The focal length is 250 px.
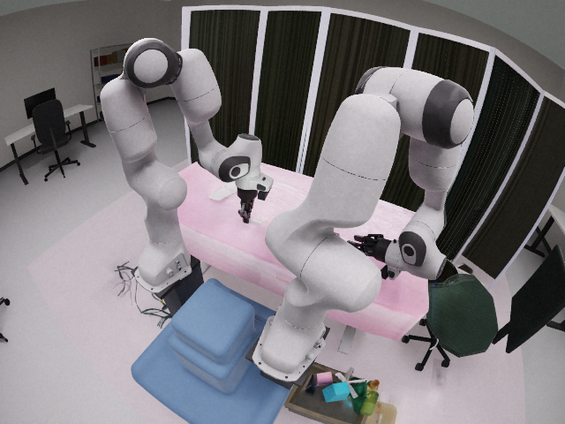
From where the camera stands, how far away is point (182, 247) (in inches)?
29.85

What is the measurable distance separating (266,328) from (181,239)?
0.389 metres

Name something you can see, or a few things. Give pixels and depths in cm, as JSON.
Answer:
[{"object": "office chair", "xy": [455, 300], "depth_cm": 109.5}]

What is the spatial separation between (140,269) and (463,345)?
1.457m

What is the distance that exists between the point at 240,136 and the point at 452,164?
1.942ft

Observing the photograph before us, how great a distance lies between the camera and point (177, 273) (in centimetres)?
76.8

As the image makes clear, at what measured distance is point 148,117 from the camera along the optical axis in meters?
0.489

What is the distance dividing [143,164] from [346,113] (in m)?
0.537

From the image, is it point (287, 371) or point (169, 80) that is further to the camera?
point (287, 371)

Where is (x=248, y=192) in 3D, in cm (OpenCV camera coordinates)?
(-11.6, -6.8, 82.8)

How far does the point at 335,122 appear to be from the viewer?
320 millimetres

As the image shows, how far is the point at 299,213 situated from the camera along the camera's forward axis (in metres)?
0.409

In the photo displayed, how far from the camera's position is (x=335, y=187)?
334 millimetres

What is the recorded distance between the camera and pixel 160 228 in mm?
657

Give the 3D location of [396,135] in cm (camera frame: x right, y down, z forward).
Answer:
(15.6, -10.4, 30.0)

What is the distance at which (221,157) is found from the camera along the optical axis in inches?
27.14

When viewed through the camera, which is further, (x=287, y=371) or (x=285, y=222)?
(x=287, y=371)

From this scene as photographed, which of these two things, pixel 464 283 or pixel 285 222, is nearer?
pixel 285 222
